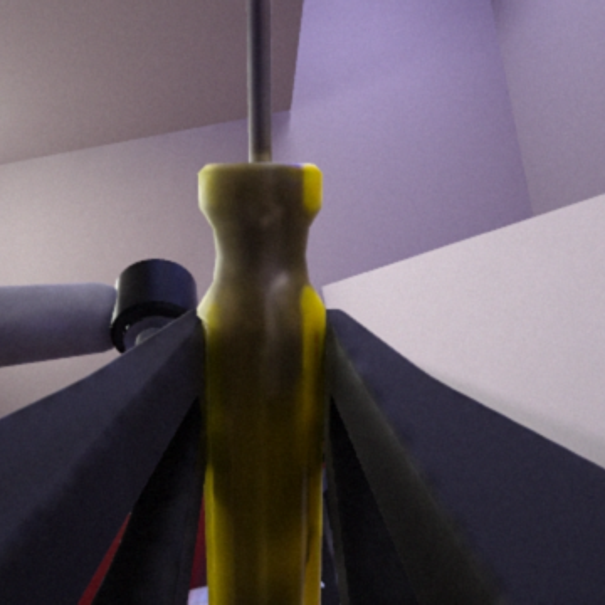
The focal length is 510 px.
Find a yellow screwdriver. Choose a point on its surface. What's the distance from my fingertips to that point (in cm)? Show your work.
Where the fingertips would meet: at (266, 340), depth ≈ 8.7 cm
Yellow screwdriver: at (264, 229), depth ≈ 6.9 cm
Ahead = object depth - fingertip depth = 6.9 - 8.7 = -1.8 cm
Right of the fingertips ≈ 0.0 cm
Down from the fingertips ≈ -1.6 cm
Straight-line distance = sqrt(ahead^2 + right^2 + down^2) = sqrt((-1.8)^2 + 0.0^2 + (-1.6)^2) = 2.4 cm
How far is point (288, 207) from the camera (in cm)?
6.7
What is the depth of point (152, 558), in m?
0.064
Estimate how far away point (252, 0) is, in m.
0.068
